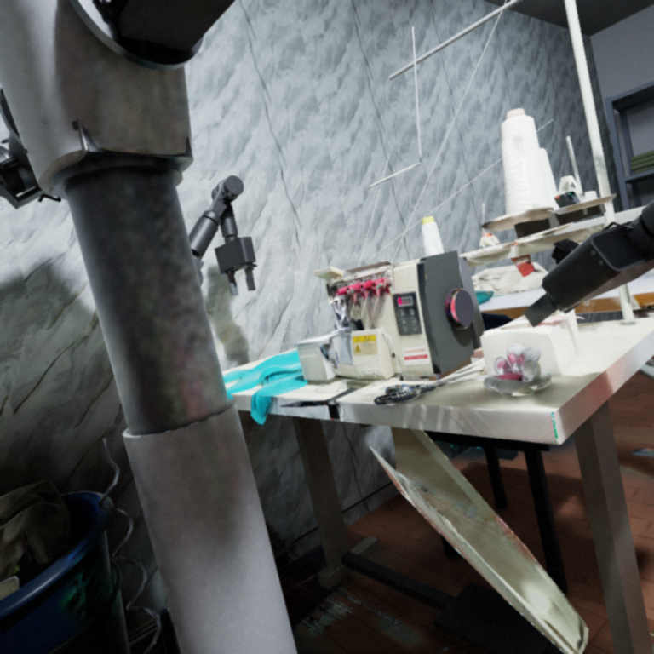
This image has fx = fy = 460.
For the log: distance between the scrap chute at (445, 511) and the white thread cone at (518, 134)? A rough figure will do. Reply in plain English.

The straight-line distance between the scrap chute at (445, 511) and the white thread cone at (518, 134) is 0.62 m.

How far into the scene is the scrap chute at (445, 511), counting from the camera? A rough figure will do. Reply in plain English.

Relative to the camera, the scrap chute at (445, 511) sits at a depth of 0.75 m.

Do you think the thread stand at (569, 215) or the spot at (176, 594) is closer to the camera? Reply in plain English.

Looking at the thread stand at (569, 215) and the spot at (176, 594), the camera sits closer to the spot at (176, 594).

which is deeper the spot at (438, 605) or the white thread cone at (518, 134)
Reply in plain English.

Given the spot at (438, 605) and the white thread cone at (518, 134), the farther one from the lens is the spot at (438, 605).

dist the spot at (149, 102) to the thread stand at (569, 215)? A rough figure will do. Reply in plain English.

The Euclidean distance from the spot at (149, 102) to the thread stand at (569, 215) measures 0.70 m.

the spot at (546, 646) vs the spot at (197, 530), which is further away
Reply in plain English.

Comparing the spot at (197, 530) and the spot at (546, 646), the more distant object is the spot at (546, 646).

Along the viewing direction, how far away is the spot at (14, 572)? A rough figure will do. Reply in plain English.

The estimated depth of the spot at (14, 572) from the camera is 1.03 m.

How far back from the lens is the spot at (547, 584)? A rough figure will do. Reply in plain English.

In this image, the depth of the spot at (547, 584) is roughly 0.65 m.

